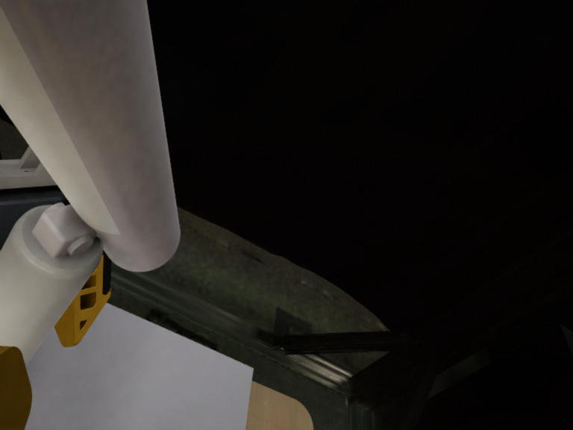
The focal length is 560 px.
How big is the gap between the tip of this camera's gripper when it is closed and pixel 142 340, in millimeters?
487

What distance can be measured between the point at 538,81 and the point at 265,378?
0.948m

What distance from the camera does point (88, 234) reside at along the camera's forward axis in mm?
133

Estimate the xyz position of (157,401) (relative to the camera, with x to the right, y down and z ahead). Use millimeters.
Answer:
(-119, 172, 520)

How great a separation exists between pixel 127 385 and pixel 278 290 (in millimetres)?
1190

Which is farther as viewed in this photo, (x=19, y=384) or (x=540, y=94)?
(x=540, y=94)

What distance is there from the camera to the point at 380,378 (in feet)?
4.889

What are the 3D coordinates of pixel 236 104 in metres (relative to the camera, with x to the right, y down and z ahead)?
(-0.094, -0.207, 1.049)

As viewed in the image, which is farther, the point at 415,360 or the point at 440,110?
the point at 415,360

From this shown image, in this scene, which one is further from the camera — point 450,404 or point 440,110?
point 450,404

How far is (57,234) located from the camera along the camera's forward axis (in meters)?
0.127

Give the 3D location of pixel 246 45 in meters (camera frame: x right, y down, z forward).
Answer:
(-0.069, -0.293, 0.975)

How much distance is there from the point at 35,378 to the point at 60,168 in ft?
1.426

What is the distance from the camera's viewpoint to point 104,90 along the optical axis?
2.90 inches

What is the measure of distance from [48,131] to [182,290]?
4.587ft

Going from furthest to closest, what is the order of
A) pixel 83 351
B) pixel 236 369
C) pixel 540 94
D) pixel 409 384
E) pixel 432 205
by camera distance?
pixel 409 384 > pixel 432 205 > pixel 540 94 > pixel 236 369 > pixel 83 351

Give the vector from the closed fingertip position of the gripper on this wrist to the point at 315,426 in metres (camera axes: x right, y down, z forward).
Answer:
(0.071, 0.519, 1.359)

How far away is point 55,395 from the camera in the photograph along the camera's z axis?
0.469 m

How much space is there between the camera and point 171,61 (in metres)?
1.003

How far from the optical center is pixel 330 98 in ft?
3.436

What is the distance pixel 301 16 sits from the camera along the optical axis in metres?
0.930

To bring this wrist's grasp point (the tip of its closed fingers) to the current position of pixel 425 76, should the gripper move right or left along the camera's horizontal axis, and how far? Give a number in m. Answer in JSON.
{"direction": "right", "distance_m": 0.240}

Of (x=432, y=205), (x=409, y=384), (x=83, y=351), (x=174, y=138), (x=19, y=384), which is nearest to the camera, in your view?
(x=19, y=384)

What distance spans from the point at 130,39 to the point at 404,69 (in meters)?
0.972

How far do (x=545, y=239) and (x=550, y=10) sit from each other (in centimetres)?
51.0

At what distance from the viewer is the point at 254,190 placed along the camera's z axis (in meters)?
1.196

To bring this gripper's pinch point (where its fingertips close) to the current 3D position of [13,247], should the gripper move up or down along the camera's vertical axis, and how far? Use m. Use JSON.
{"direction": "up", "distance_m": 0.021}
